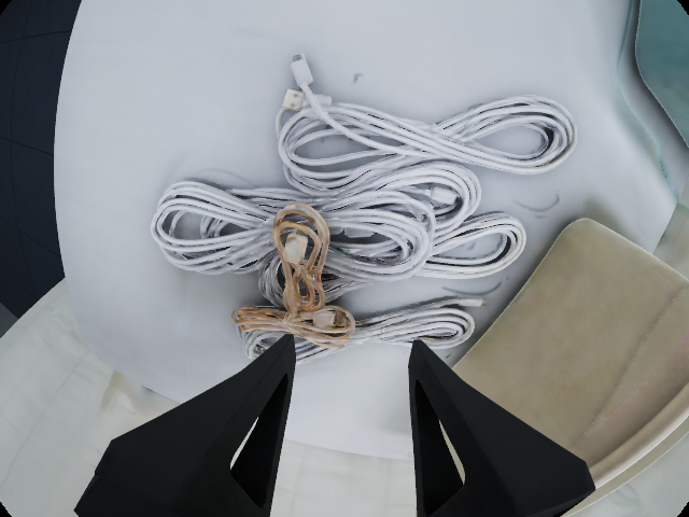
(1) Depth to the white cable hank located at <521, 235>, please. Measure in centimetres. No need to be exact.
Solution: 17 cm
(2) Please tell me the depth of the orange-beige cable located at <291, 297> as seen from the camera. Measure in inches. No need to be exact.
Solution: 7 in
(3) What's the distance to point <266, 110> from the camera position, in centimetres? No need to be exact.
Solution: 16 cm
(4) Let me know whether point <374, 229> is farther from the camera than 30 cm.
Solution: no
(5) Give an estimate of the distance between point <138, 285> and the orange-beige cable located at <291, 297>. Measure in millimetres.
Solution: 164 mm
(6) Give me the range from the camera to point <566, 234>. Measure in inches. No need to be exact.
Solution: 7 in
